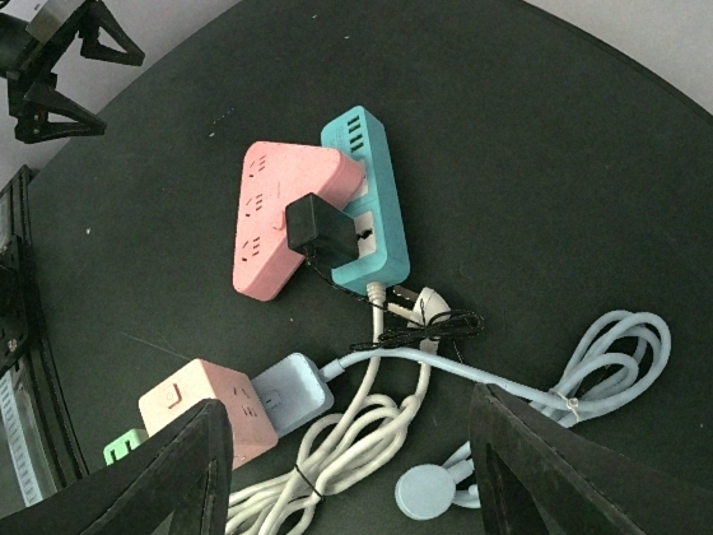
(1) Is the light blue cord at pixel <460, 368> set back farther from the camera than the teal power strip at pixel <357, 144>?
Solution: no
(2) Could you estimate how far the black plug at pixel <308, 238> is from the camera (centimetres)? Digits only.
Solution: 26.0
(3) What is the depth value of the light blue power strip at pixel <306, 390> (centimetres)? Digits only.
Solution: 27.7
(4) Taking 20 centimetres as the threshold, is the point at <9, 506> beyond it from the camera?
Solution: yes
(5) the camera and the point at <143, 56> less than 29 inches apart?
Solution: yes
